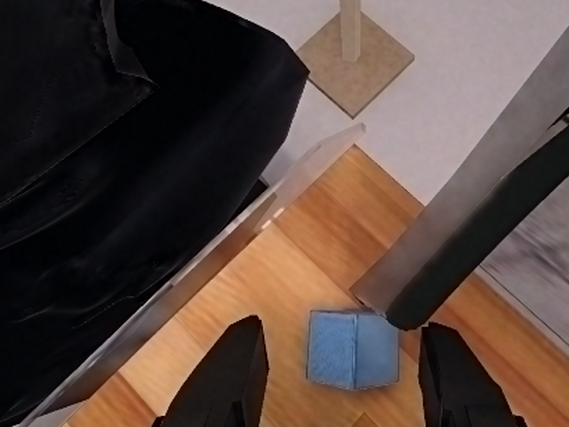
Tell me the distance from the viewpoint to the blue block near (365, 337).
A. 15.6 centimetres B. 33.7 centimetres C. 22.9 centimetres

A.

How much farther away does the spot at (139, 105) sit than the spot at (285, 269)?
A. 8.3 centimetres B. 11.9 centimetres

B.

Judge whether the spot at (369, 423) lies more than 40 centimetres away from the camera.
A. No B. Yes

A.

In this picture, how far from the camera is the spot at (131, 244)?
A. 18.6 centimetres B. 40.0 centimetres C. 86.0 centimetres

B.

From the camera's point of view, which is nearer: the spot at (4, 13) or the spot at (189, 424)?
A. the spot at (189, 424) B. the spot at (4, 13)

A.

